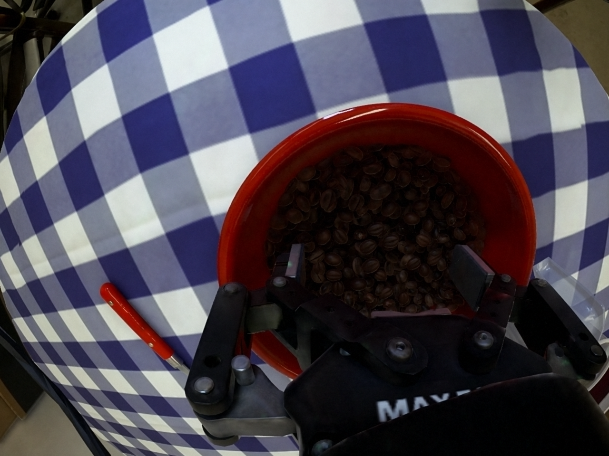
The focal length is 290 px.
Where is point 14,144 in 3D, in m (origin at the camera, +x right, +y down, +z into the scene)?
(-0.274, -0.079, 0.166)

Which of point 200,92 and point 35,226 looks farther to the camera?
point 35,226

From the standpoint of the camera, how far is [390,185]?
148 millimetres

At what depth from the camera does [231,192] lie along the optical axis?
0.17 meters

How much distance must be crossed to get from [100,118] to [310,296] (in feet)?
0.61

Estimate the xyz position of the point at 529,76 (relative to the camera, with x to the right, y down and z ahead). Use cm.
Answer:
(14.8, -9.9, 13.0)

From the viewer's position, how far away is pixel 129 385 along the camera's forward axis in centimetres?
26.5

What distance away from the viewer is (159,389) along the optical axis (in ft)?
0.85

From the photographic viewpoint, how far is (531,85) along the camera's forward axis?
0.13 metres

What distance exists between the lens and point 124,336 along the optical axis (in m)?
0.23

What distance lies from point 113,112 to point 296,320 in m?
0.18

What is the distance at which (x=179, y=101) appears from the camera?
0.15m

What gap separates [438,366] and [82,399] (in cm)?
51.5

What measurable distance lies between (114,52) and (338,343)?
0.21 meters

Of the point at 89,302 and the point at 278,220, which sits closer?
the point at 278,220

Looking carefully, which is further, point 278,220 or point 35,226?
point 35,226

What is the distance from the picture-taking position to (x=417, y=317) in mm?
91
